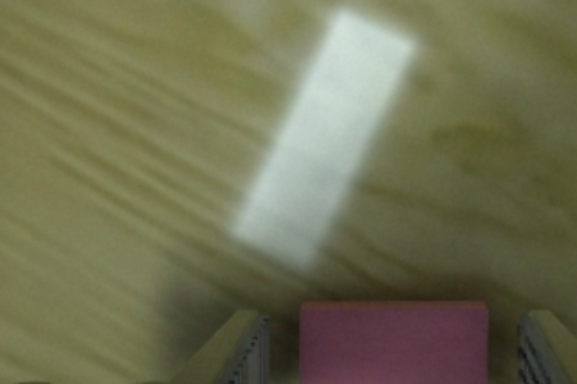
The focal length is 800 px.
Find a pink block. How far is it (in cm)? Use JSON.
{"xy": [426, 363], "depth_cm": 19.3}
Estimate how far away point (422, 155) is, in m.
0.200
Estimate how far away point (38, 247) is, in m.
0.200
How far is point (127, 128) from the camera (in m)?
0.200
